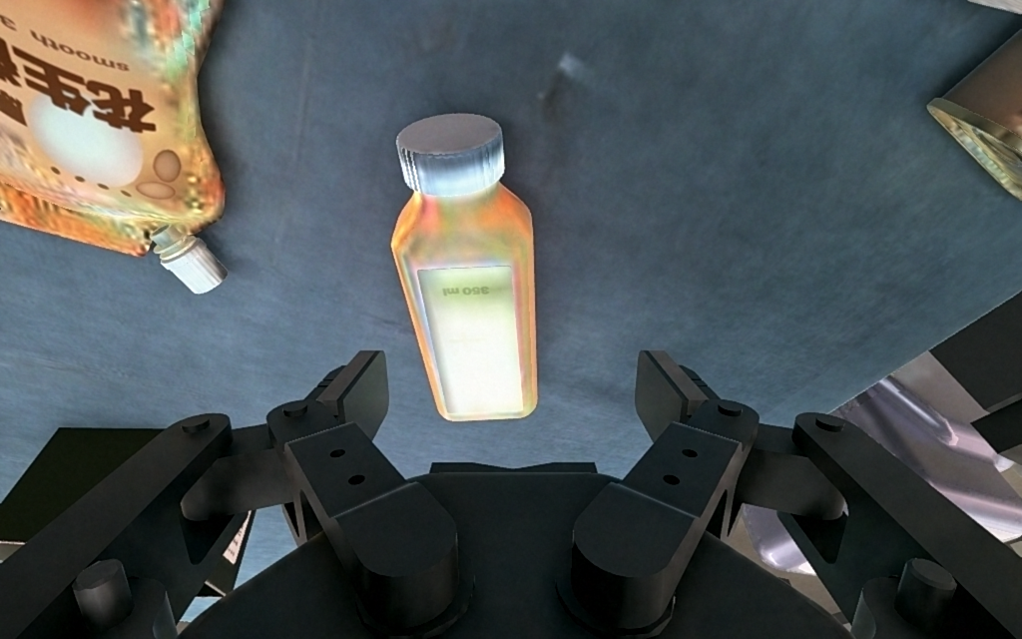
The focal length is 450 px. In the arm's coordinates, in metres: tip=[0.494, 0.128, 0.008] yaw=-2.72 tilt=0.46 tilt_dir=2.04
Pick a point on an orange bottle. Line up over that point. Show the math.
Orange bottle: at (444, 258)
Going straight down, the gripper lands at: (507, 269)
Error right in the image ≈ -0.027 m
Error up in the image ≈ 0.006 m
Image right, in the arm's axes = (cos(yaw), sin(yaw)) = (cos(-2.72), sin(-2.72)) = (-0.912, -0.409)
Image up, in the arm's axes = (-sin(yaw), cos(yaw)) = (0.409, -0.912)
Move = error right · image right + error up · image up = -0.027 · (-0.912, -0.409) + 0.006 · (0.409, -0.912) = (0.027, 0.006) m
Target = tip + move = (0.494, 0.128) + (0.027, 0.006) = (0.521, 0.134) m
Distance to move = √(0.027² + 0.006²) = 0.028 m
Lined up before moving (within 0.02 m)? 0.028 ≥ 0.02, so no
